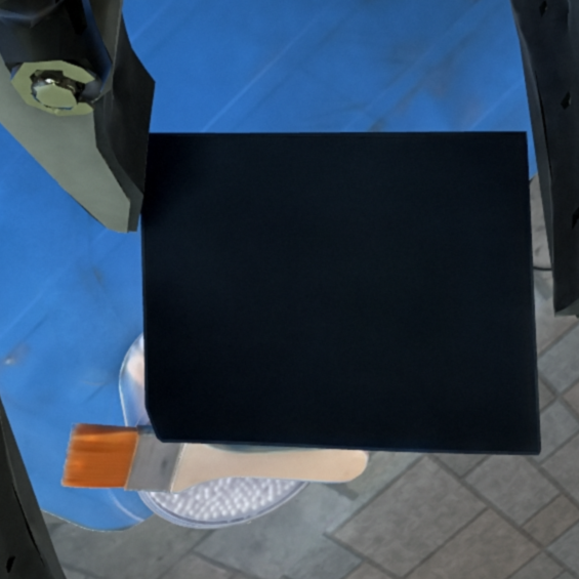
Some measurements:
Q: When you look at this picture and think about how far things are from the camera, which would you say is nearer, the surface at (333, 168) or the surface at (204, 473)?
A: the surface at (333, 168)
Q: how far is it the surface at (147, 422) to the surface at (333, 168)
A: 21.7 centimeters
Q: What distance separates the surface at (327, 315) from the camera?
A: 12.2 centimeters
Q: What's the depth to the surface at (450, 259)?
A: 12.2 centimeters
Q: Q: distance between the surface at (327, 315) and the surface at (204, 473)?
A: 22.4 centimeters
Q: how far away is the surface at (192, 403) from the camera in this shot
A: 12.3 centimeters
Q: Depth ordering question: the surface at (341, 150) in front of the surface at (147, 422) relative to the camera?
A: yes
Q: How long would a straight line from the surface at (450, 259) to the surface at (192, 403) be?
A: 4.9 centimeters
